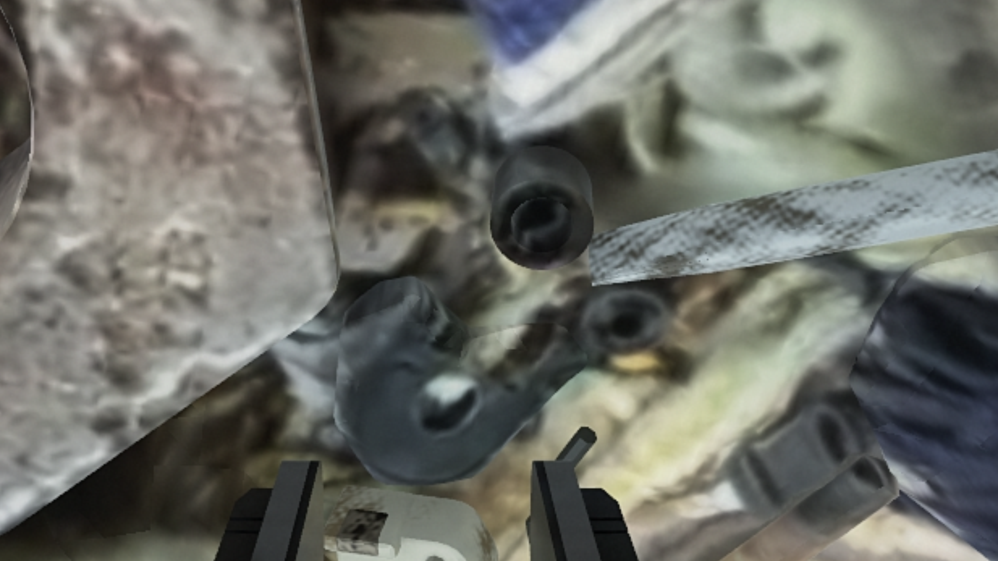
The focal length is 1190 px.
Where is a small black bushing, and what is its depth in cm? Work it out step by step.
Position in the image: (550, 217)
Edge pixels: (541, 145), (541, 269)
Size in pixels = 269 - 145 = 124 px
Physical size ≈ 3.0 cm
Depth = focal length * physical size / size in pixels = 1190 * 3.0 / 124 = 28.8 cm
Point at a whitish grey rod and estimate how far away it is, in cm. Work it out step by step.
Position in the image: (832, 225)
Edge pixels: (817, 184), (829, 253)
Size in pixels = sqrt((829 - 817)^2 + (253 - 184)^2) = 70 px
Physical size ≈ 1.6 cm
Depth = focal length * physical size / size in pixels = 1190 * 1.6 / 70 = 27.2 cm
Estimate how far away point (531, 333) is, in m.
0.329
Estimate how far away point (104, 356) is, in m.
0.257
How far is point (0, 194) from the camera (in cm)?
27.4
